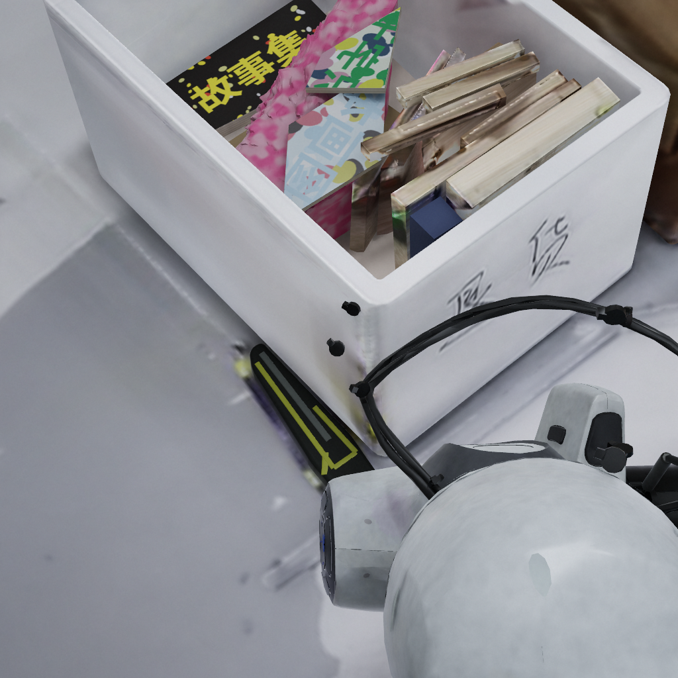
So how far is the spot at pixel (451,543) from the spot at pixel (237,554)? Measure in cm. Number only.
65.0

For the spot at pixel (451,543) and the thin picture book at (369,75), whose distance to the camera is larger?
thin picture book at (369,75)

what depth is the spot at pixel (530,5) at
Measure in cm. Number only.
105.5

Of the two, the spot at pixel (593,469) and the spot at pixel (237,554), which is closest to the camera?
spot at pixel (593,469)

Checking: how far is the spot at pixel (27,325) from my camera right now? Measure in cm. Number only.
117.6

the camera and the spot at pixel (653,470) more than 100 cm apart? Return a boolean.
False

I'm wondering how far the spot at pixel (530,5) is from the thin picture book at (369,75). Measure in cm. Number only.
12.9

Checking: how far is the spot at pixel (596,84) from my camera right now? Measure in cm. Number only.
101.7

